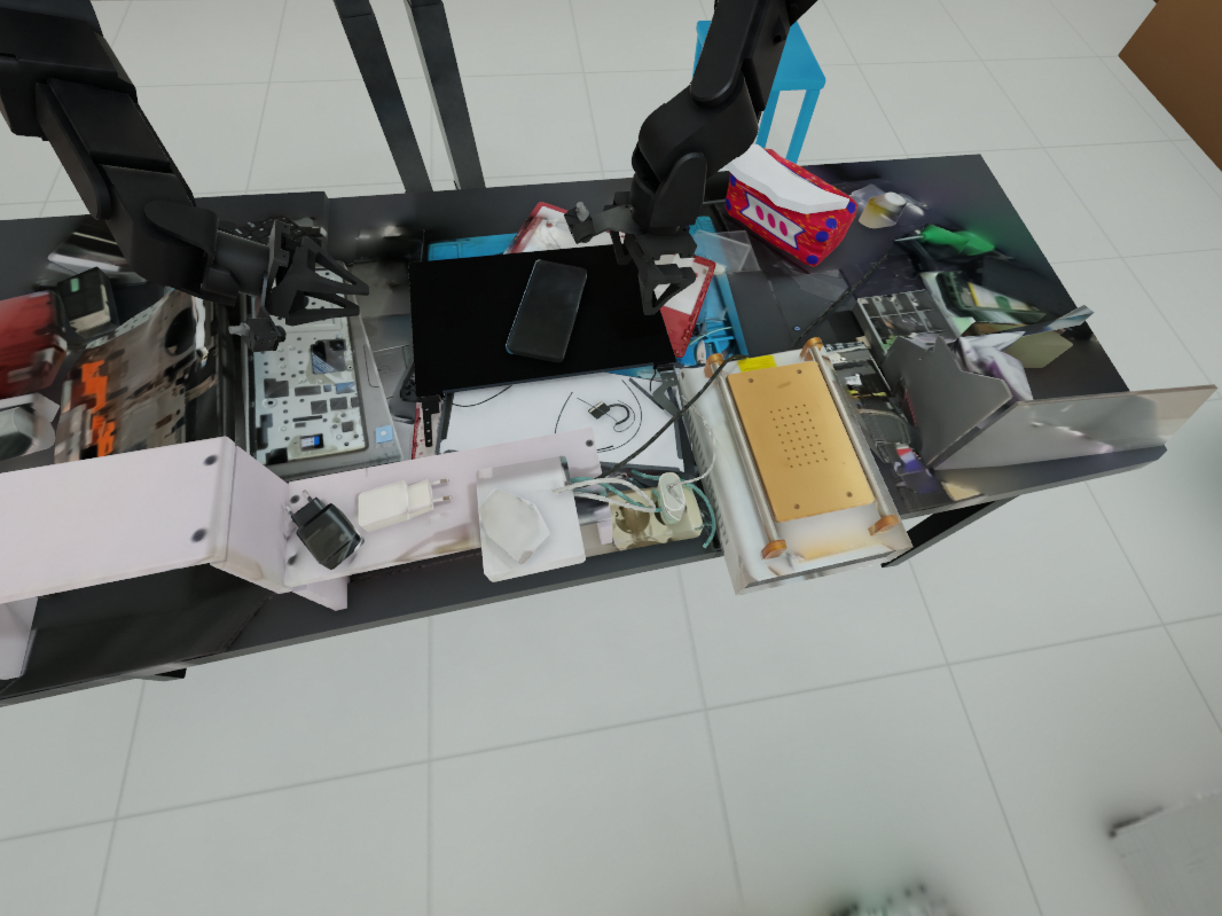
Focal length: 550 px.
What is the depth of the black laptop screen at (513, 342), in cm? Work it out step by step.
Actual size ≈ 33.5 cm
Endpoints: (413, 355), (664, 323)
Size in pixels = √((664 − 413)² + (355 − 323)²) = 253 px
Depth = focal length × actual size / size in pixels = 550 × 33.5 / 253 = 72.8 cm
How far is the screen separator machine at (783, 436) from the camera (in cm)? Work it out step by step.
Actual size ≈ 28.2 cm
Endpoints: (759, 354), (825, 575)
Size in pixels = √((825 − 759)² + (575 − 354)²) = 231 px
Depth = focal length × actual size / size in pixels = 550 × 28.2 / 231 = 67.1 cm
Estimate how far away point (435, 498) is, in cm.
56.3
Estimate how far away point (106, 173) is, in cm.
52.2
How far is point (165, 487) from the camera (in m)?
0.448
